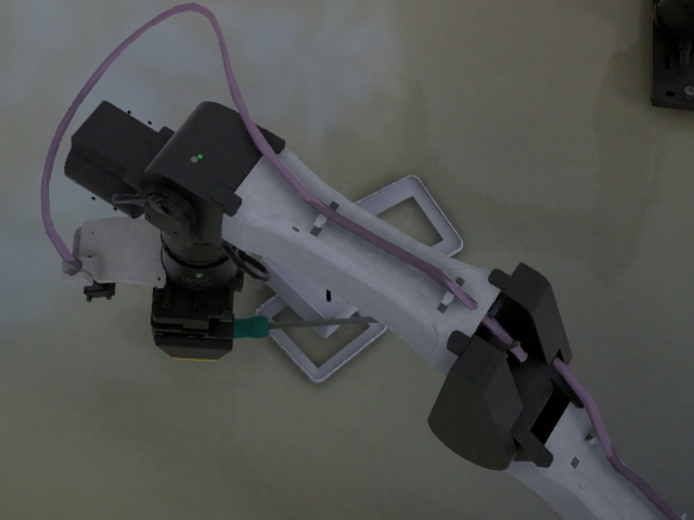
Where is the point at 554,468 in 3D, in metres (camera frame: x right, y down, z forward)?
(0.140, 0.141, 1.035)

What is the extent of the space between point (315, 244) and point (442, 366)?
0.11 metres

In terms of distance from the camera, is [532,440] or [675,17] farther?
[675,17]

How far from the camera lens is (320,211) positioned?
97.9cm

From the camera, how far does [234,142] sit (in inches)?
39.55

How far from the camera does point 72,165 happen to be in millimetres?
1084

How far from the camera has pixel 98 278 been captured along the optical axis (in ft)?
3.78

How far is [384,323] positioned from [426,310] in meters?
0.05

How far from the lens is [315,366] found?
1.34 metres

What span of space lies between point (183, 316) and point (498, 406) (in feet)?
0.93

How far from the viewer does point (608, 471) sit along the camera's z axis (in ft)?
3.49

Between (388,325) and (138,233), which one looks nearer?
(388,325)

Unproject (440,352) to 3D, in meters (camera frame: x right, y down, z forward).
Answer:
(0.060, 0.059, 0.975)

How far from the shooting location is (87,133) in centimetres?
106.2

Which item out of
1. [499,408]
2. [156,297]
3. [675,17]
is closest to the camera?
[499,408]

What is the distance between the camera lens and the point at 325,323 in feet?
4.26

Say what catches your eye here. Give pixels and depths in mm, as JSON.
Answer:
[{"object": "green screwdriver", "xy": [241, 325], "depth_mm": 1307}]

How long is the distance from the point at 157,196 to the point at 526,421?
285 mm
